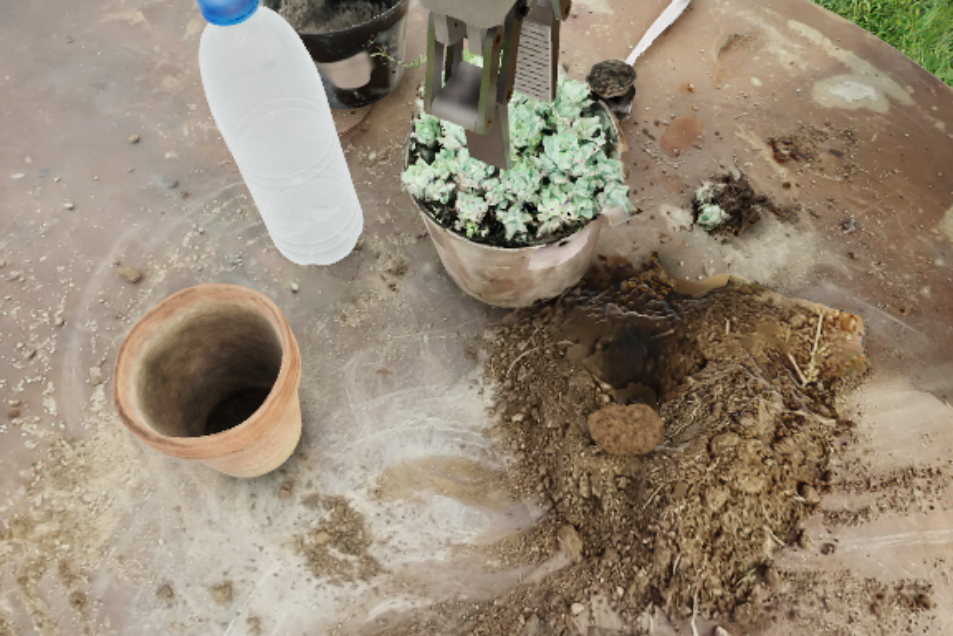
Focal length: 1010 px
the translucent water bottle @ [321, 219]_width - 66 mm
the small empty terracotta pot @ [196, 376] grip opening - 110 mm
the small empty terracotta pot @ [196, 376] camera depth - 661 mm
